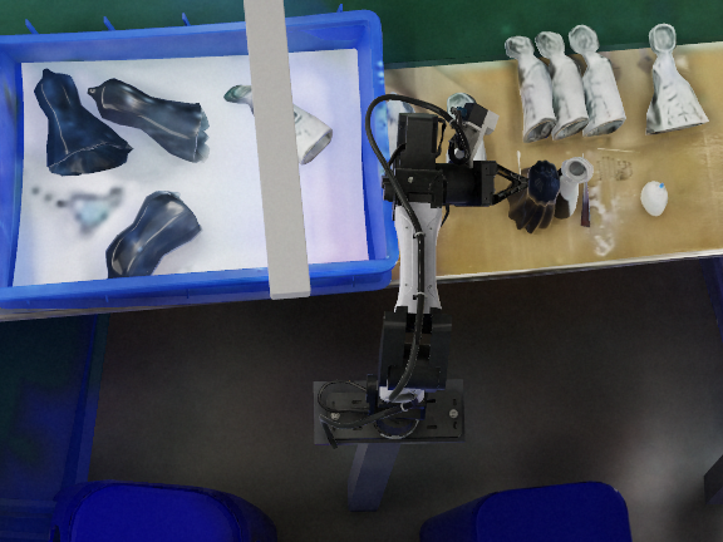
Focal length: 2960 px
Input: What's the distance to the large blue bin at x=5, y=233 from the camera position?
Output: 440 centimeters
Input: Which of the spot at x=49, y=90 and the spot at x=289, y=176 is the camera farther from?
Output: The spot at x=49, y=90
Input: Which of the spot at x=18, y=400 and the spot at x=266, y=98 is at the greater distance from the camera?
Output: The spot at x=18, y=400
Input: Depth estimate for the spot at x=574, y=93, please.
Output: 451 centimeters
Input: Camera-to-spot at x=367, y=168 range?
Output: 449 centimeters
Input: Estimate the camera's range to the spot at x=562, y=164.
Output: 438 centimeters
